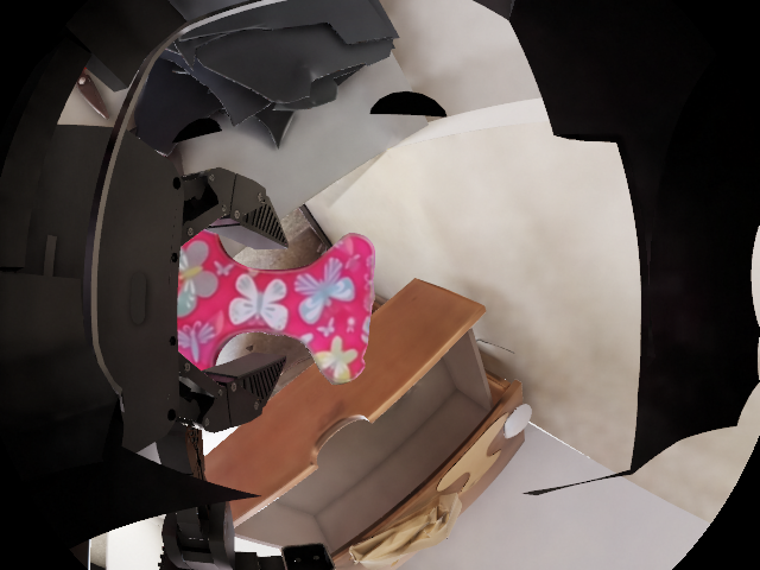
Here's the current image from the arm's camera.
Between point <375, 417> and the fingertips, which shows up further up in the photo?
The fingertips.

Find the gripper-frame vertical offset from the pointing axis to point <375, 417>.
Down 5.5 in.

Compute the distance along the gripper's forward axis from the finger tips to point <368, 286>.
1.7 in.

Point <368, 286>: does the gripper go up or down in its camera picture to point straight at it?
Up.

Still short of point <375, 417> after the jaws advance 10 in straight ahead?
No.

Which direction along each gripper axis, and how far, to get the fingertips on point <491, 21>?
Right 8.8 in, up 14.1 in, forward 0.9 in.

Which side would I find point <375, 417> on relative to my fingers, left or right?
Right.

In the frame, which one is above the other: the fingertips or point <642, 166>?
Point <642, 166>.

